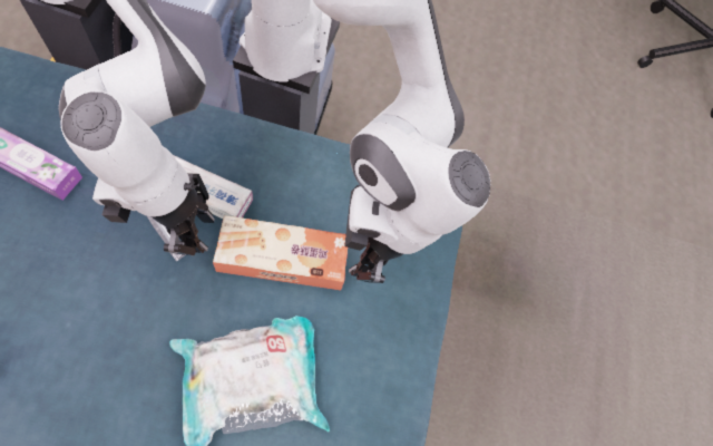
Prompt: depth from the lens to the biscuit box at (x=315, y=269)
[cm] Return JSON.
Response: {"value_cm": 90.4}

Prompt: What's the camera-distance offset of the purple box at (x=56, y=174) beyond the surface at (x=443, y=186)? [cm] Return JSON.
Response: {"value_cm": 31.1}

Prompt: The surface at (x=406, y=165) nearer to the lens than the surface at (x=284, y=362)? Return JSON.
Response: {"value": true}

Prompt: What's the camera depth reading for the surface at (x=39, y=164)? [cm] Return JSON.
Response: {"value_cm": 92.7}

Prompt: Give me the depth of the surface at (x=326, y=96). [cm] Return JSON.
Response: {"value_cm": 179.1}

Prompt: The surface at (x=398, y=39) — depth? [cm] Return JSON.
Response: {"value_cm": 64.7}

